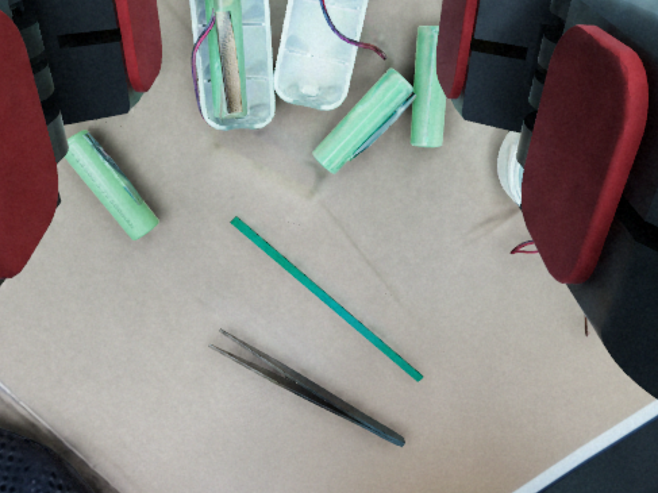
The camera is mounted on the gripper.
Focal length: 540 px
Which lies at a shorter distance from the camera: the spot at (404, 327) or the spot at (2, 211)? the spot at (2, 211)
Which one is more in the foreground, the spot at (169, 46) or the spot at (505, 250)? the spot at (169, 46)
Calculate the distance from the spot at (169, 46) to the spot at (2, 211). around 6.6 inches
Range to the spot at (145, 369)? around 10.7 inches
For this image, determine the depth of the spot at (376, 326). around 10.7 inches
Now find how far the spot at (145, 369) is from the spot at (404, 327). around 5.0 inches
If I'm looking through this camera, how far away is the spot at (77, 264)? around 9.9 inches
